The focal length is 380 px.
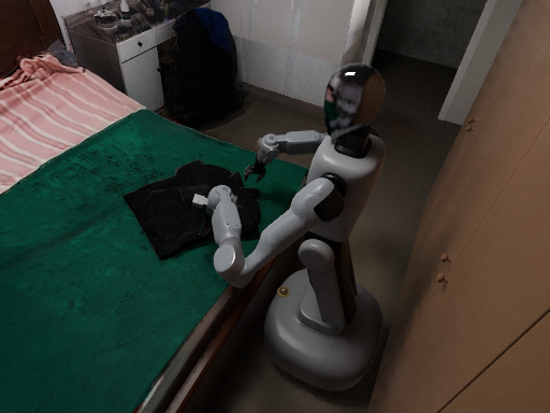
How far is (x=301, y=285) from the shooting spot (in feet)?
6.527

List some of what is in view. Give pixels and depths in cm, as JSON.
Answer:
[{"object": "pink striped bed sheet", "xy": [57, 127], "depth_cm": 234.9}]

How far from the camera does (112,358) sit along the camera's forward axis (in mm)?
1354

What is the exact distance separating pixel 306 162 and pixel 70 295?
2104 mm

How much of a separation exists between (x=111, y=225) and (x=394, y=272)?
5.544ft

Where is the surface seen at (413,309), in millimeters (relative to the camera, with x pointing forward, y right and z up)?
(1595, 577, -429)

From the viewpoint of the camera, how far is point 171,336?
1451mm

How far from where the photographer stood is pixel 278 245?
1.147 metres

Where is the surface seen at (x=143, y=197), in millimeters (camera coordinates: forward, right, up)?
(1942, -670, 46)

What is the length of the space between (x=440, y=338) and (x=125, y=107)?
236.4cm

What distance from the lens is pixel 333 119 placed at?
1156 millimetres

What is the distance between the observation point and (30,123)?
7.530ft

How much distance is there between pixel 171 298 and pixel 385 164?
229.7 centimetres

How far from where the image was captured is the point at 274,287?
2.122 m

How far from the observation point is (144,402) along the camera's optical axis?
1.292 meters

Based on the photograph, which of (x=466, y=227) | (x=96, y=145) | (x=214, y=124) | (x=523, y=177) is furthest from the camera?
(x=214, y=124)

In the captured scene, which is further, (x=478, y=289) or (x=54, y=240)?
(x=54, y=240)

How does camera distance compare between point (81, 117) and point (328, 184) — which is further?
point (81, 117)
